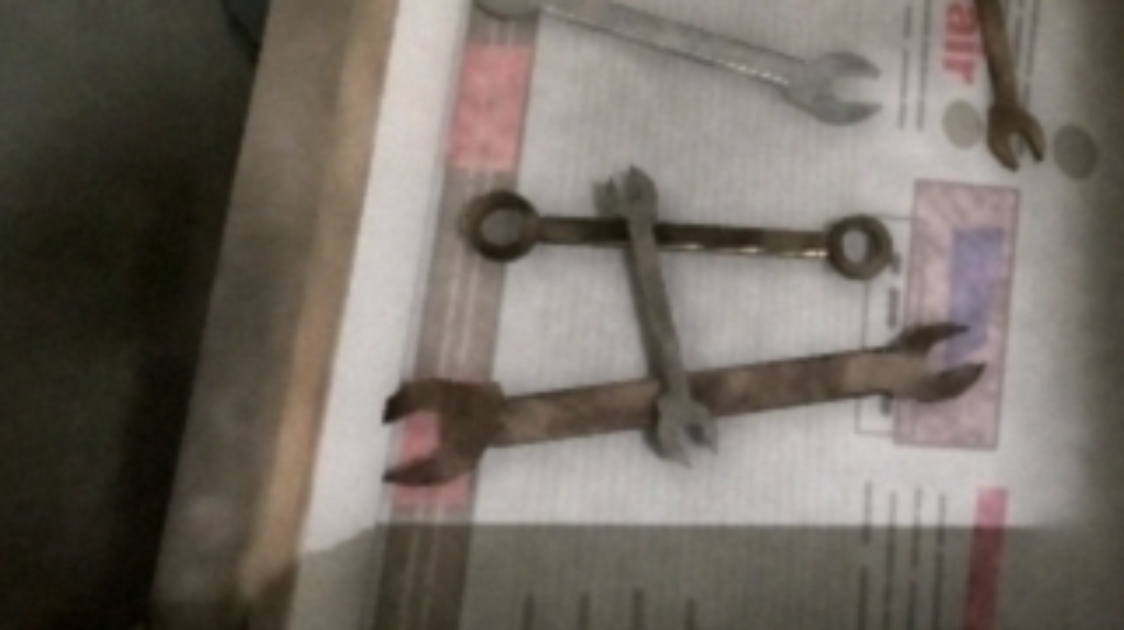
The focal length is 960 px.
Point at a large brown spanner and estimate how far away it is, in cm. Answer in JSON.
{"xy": [495, 421], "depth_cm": 28.3}
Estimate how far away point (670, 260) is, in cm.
30.0
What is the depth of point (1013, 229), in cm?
31.1
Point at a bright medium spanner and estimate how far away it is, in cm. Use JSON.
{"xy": [803, 96], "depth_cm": 30.7}
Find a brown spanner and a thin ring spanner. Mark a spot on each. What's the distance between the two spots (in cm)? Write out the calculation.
Brown spanner: at (989, 15), depth ≈ 31.8 cm
Thin ring spanner: at (814, 246), depth ≈ 29.9 cm
Difference in the image plane ≈ 9.9 cm
Depth difference = 31.8 - 29.9 = 1.9 cm
Distance = sqrt(difference in the image plane^2 + depth difference^2) = sqrt(9.9^2 + 1.9^2) = 10.1 cm
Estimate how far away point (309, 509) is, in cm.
25.1
